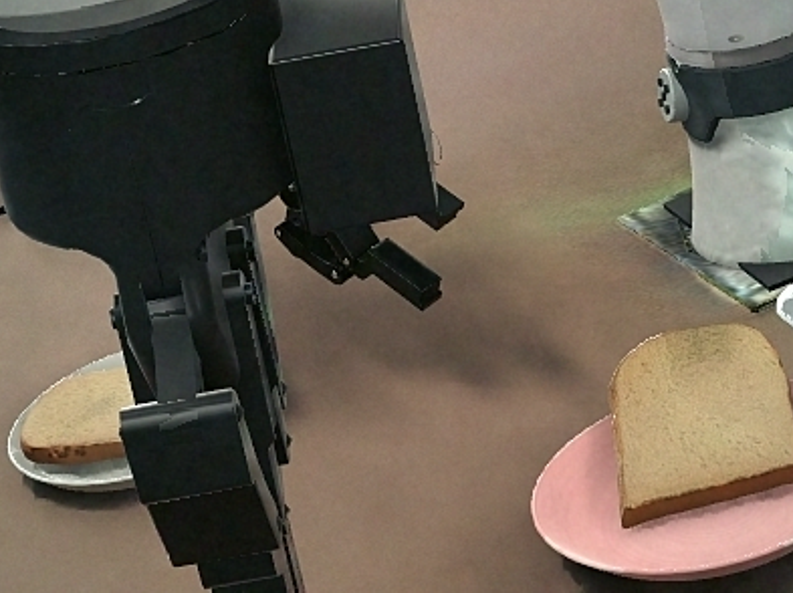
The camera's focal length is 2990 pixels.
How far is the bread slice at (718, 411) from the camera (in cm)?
172.9
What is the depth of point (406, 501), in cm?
180.5
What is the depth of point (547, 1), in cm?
249.6
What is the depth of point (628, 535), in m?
1.700
